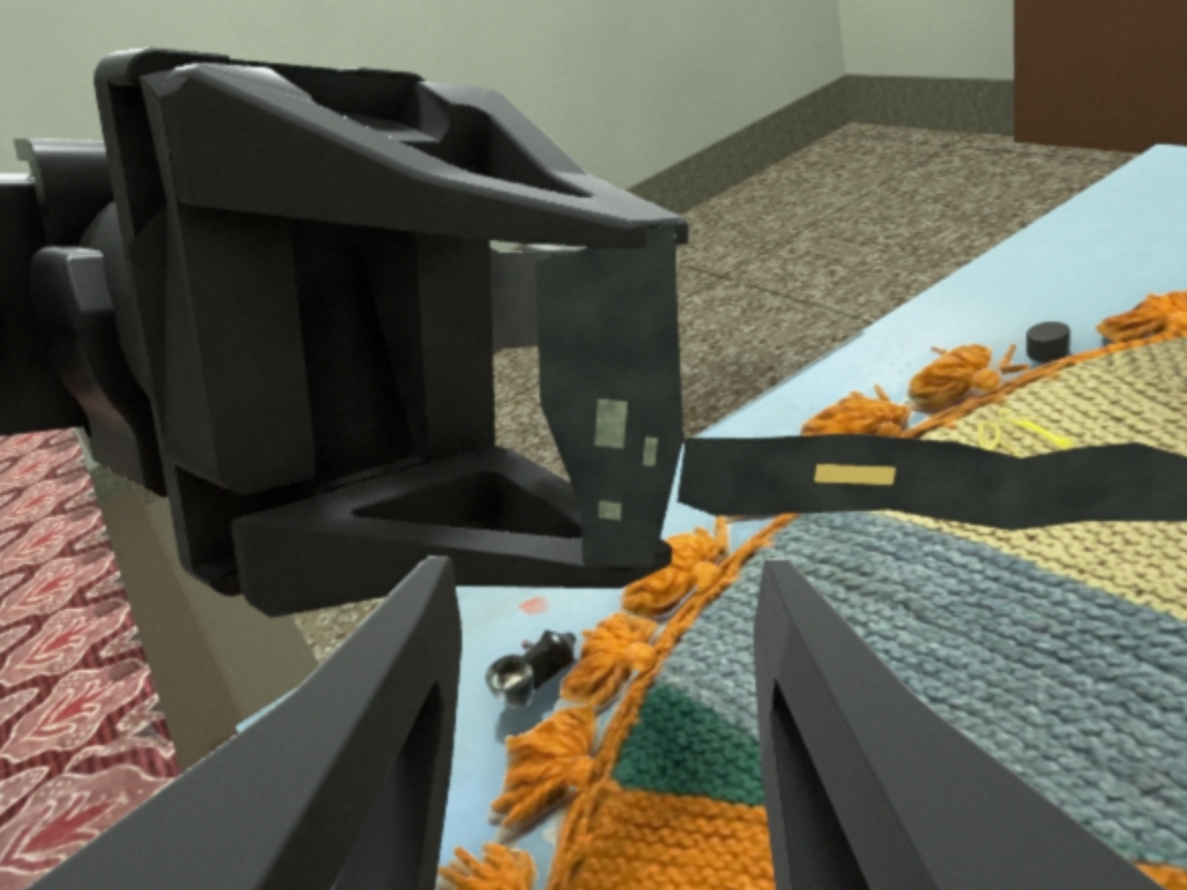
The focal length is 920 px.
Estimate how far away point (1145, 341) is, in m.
0.348
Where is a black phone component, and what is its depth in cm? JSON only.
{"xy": [630, 451], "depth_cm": 13.8}
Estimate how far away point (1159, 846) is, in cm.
20.6
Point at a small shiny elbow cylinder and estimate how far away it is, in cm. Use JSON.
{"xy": [530, 675], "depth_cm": 29.6}
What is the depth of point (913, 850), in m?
0.060
